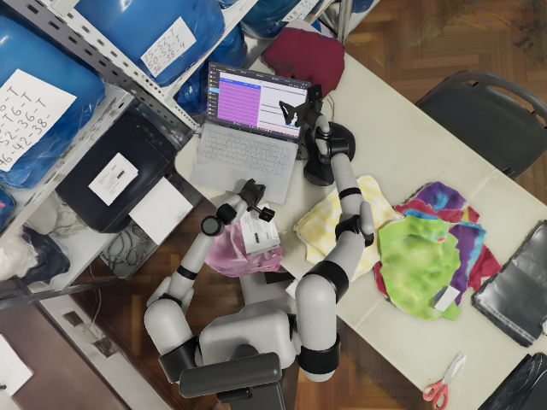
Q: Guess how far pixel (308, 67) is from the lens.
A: Roughly 1.25 meters
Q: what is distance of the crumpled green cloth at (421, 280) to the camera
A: Roughly 1.15 meters
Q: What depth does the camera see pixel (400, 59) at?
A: Roughly 1.96 meters
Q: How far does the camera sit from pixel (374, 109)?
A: Roughly 1.25 meters
